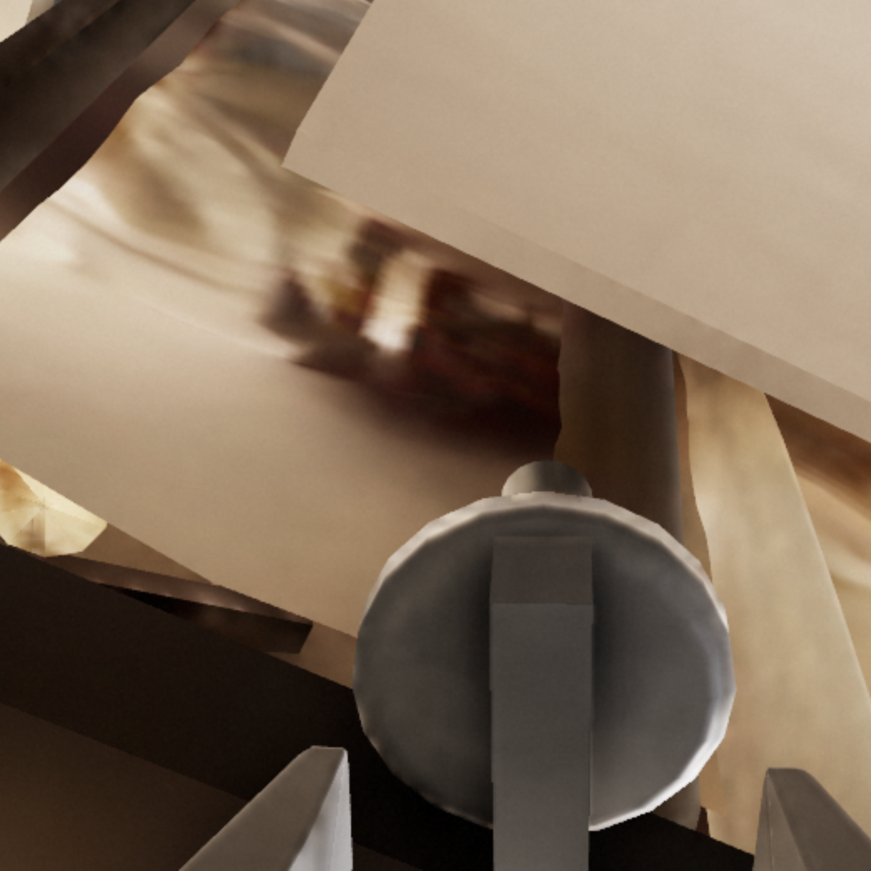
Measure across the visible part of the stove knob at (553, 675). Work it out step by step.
Actual size ≈ 3.3 cm
Opposite edges: (414, 536), (672, 794)
Size in the image = √((672 - 414)² + (794 - 536)²) = 365 px
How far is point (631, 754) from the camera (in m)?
0.13
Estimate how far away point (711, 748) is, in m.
0.13
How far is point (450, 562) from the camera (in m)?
0.13
